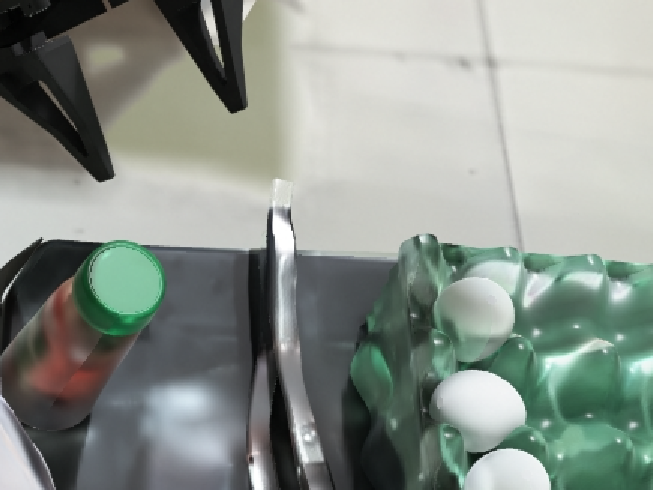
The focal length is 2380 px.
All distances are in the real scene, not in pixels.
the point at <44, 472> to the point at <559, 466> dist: 0.38 m
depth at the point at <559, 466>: 1.24 m
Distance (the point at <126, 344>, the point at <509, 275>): 0.22 m
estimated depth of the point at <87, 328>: 1.14 m
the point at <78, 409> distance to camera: 1.22 m
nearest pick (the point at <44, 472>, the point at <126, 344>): the point at <44, 472>
